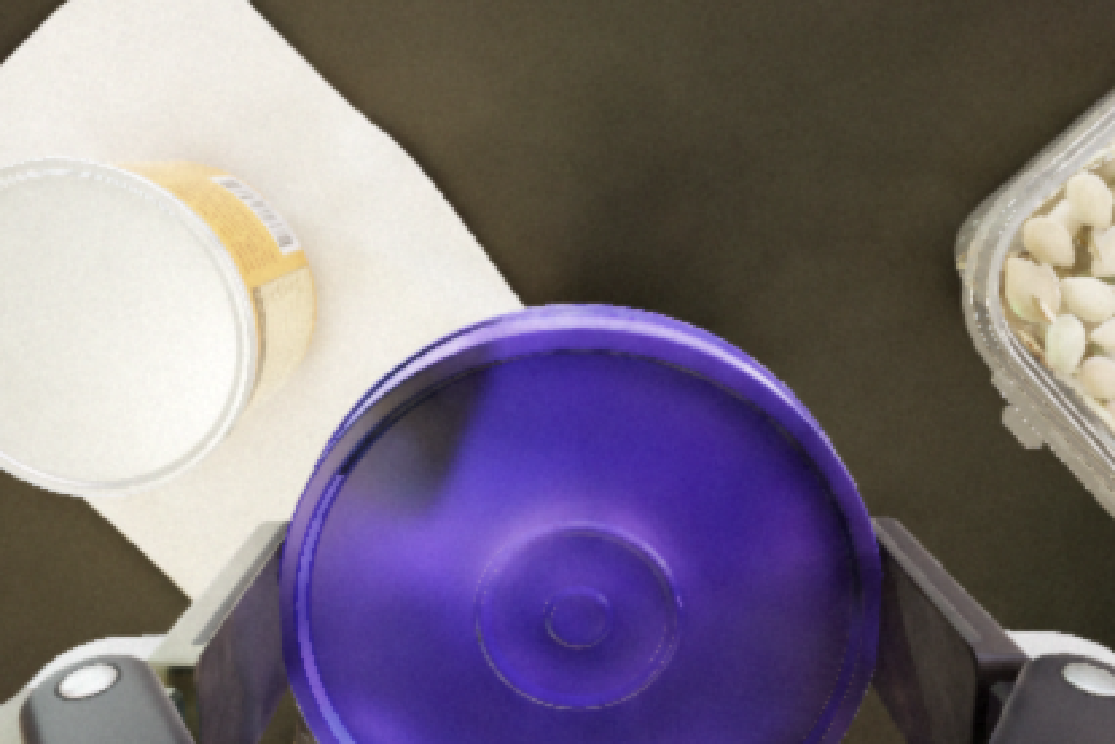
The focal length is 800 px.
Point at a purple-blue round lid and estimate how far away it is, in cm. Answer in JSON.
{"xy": [525, 608], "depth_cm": 11.4}
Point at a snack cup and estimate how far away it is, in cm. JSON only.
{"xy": [141, 382], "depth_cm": 20.3}
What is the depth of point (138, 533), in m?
0.277
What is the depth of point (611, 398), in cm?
10.8
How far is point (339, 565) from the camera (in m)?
0.113
